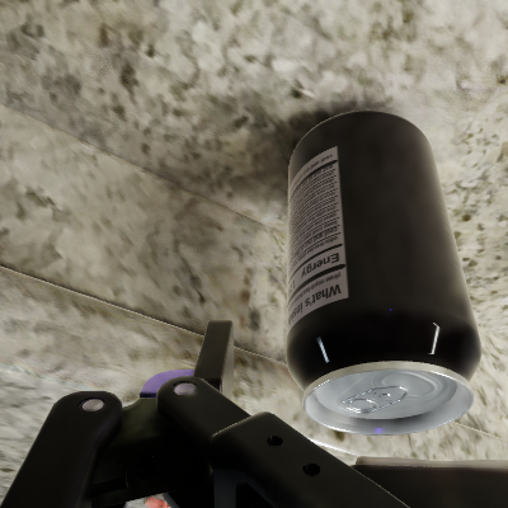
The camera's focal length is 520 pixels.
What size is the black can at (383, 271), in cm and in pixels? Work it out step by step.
Actual size ≈ 12.6 cm
Edge pixels: (383, 111), (383, 435)
Size in pixels = 435 - 111 = 324 px
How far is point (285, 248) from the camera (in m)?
0.28
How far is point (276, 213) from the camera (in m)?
0.28
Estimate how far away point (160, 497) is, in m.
0.29
